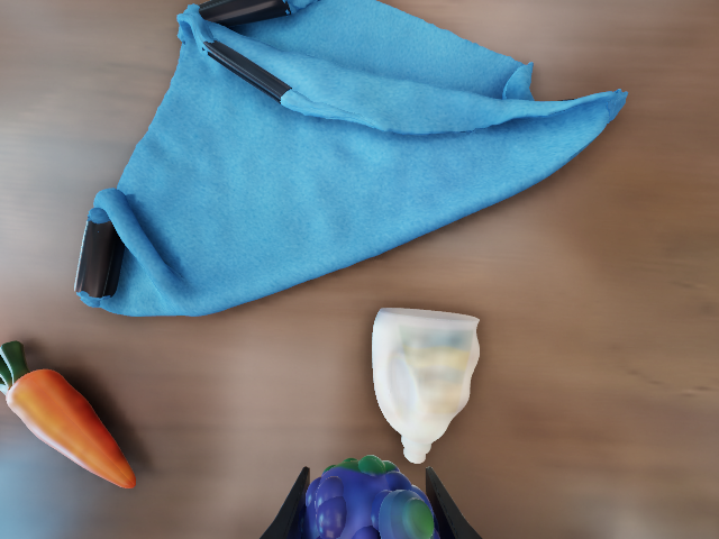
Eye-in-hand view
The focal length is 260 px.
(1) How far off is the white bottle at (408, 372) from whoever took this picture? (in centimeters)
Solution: It's roughly 15.5cm from the lens.
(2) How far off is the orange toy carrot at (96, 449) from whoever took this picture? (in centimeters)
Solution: It's roughly 16.6cm from the lens.
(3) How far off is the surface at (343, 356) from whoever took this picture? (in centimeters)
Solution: It's roughly 17.4cm from the lens.
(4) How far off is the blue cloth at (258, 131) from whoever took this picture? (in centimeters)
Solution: It's roughly 15.2cm from the lens.
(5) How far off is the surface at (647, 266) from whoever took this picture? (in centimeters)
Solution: It's roughly 16.4cm from the lens.
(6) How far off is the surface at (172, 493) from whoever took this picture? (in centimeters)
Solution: It's roughly 18.7cm from the lens.
